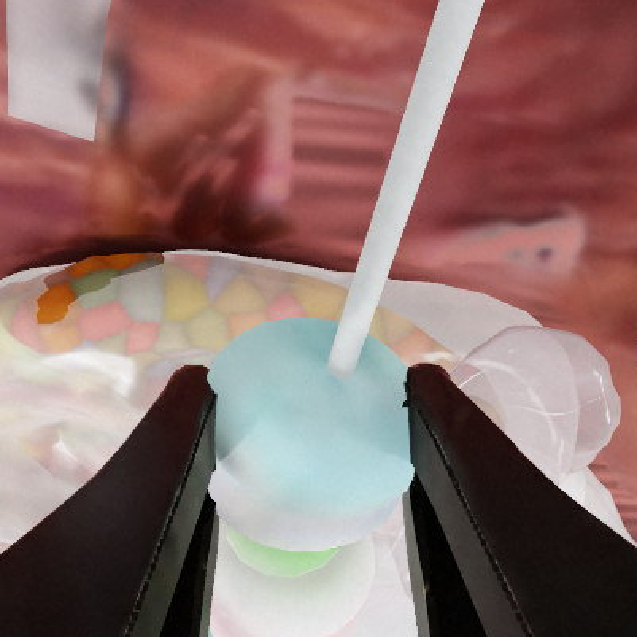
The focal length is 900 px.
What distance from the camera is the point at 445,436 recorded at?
94 mm

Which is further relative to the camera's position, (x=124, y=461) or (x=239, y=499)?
(x=239, y=499)

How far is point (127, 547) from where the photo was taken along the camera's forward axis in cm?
7.2

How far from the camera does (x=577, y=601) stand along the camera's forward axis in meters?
0.066

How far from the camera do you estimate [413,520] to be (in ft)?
0.358

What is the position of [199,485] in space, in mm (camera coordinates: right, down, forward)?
(-12, 17, 93)

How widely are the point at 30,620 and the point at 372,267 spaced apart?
0.047 metres

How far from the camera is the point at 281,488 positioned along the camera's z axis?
10.3cm

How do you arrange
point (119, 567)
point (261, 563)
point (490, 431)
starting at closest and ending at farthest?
point (119, 567), point (490, 431), point (261, 563)

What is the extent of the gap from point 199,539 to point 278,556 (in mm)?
20

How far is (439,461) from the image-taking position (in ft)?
0.299

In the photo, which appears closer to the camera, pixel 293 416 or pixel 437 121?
pixel 437 121

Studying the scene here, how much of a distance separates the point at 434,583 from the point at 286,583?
0.031 meters

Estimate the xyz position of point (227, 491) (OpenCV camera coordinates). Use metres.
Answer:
(-0.011, 0.021, 0.108)

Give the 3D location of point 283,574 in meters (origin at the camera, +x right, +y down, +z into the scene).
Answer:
(-0.005, 0.037, 0.129)

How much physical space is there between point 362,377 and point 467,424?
0.62 inches

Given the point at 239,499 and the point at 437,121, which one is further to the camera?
the point at 239,499

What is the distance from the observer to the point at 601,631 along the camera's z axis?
6.2 centimetres

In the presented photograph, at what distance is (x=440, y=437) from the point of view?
9.4 centimetres

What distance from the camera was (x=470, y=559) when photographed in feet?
0.258

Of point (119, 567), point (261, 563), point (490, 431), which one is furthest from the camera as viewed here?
point (261, 563)

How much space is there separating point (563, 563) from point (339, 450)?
0.036m
